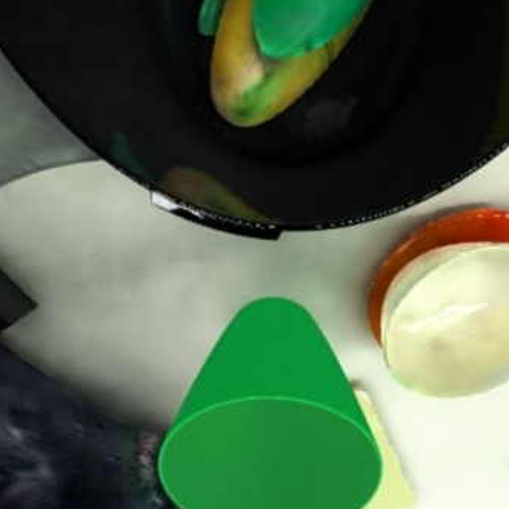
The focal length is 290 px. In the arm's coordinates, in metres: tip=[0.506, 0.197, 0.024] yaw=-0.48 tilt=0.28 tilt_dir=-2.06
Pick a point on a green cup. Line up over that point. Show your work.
Green cup: pixel (285, 466)
Spot straight below the gripper: (272, 315)
Gap right in the image ≈ 0.007 m
Gap up in the image ≈ -0.047 m
Image right, in the arm's axes = (cos(yaw), sin(yaw)) = (cos(-0.48), sin(-0.48)) = (0.887, -0.462)
Image up, in the arm's axes = (-sin(yaw), cos(yaw)) = (0.462, 0.887)
Move = gap right * image right + gap up * image up = 0.007 * (0.887, -0.462) + (-0.047) * (0.462, 0.887) = (-0.016, -0.045) m
New position = tip + move = (0.506, 0.197) + (-0.016, -0.045) = (0.490, 0.152) m
Length of the move = sqrt((-0.016)^2 + (-0.045)^2) = 0.048 m
Lined up before moving (within 0.02 m)? 0.048 >= 0.02, so no
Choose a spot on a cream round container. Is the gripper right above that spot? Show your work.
Cream round container: pixel (485, 303)
Spot straight below the gripper: (272, 315)
Gap right in the image ≈ 0.115 m
Gap up in the image ≈ 0.010 m
Image right, in the arm's axes = (cos(yaw), sin(yaw)) = (cos(-0.48), sin(-0.48)) = (0.887, -0.462)
Image up, in the arm's axes = (-sin(yaw), cos(yaw)) = (0.462, 0.887)
Move = gap right * image right + gap up * image up = 0.115 * (0.887, -0.462) + 0.010 * (0.462, 0.887) = (0.107, -0.044) m
New position = tip + move = (0.506, 0.197) + (0.107, -0.044) = (0.613, 0.153) m
Length of the move = sqrt(0.107^2 + (-0.044)^2) = 0.116 m
Lined up (within 0.02 m)? 0.116 >= 0.02, so no
